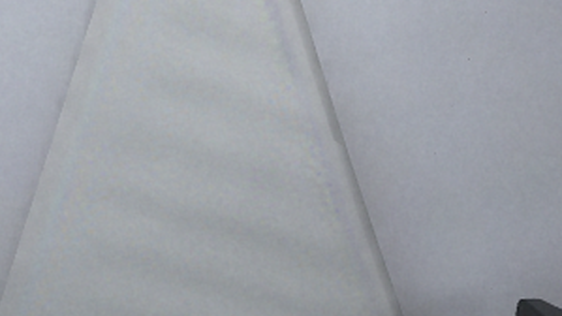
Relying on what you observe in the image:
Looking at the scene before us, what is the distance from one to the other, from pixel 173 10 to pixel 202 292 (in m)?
0.038

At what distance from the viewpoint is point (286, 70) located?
7.10 inches

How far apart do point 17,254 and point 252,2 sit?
0.045 metres

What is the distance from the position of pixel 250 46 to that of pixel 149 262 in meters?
0.032

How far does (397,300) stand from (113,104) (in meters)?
0.045

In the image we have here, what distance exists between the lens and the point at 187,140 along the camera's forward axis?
183 millimetres

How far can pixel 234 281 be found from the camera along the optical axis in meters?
0.189

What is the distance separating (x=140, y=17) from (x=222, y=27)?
10mm

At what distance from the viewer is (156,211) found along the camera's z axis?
0.185 metres

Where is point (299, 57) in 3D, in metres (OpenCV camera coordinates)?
(0.002, -0.012, 0.180)

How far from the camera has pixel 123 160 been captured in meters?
0.183

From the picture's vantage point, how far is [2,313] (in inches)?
7.42

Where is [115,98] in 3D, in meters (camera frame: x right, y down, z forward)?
(-0.021, -0.007, 0.180)

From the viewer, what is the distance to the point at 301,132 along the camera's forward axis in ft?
0.601

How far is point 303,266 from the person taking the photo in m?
0.189

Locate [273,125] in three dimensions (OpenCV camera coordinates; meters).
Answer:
(-0.001, -0.004, 0.183)

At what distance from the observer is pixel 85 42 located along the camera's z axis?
0.177 metres
